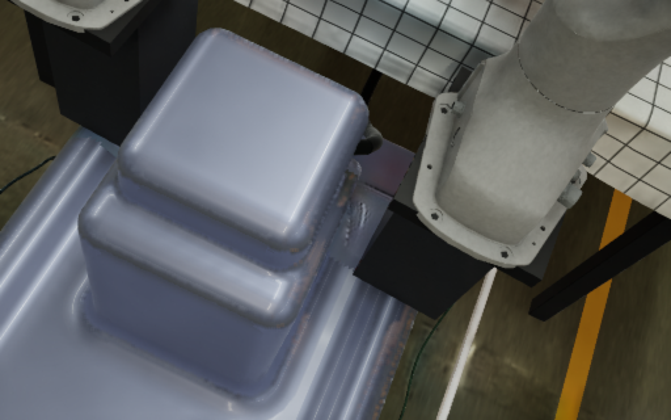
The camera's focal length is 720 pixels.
distance from camera to the spot at x=539, y=202: 69 centimeters
the spot at x=341, y=311 depth estimate: 107 centimeters
greater camera distance (the spot at x=593, y=126, the spot at x=447, y=15): the spot at x=447, y=15
the spot at x=450, y=70 depth estimate: 93 centimeters
measured depth of the spot at x=461, y=25: 89 centimeters
the spot at x=450, y=70 ↔ the spot at x=341, y=311 distance: 38 centimeters
